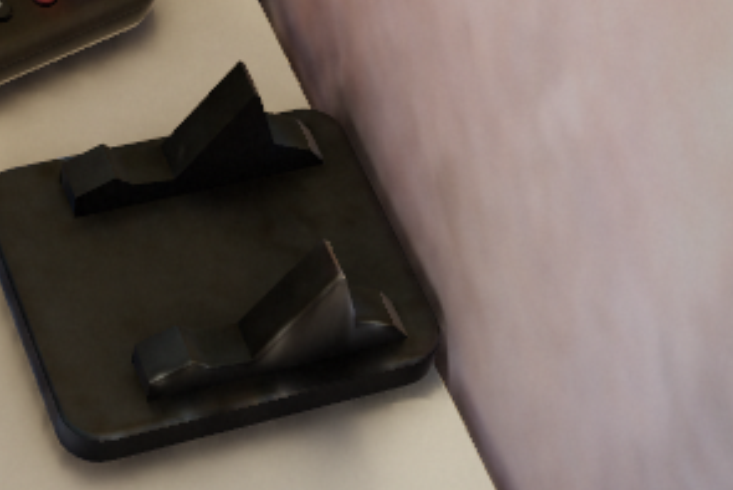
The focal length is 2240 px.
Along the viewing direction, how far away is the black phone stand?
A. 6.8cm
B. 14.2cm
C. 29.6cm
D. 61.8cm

D

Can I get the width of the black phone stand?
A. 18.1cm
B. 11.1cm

B

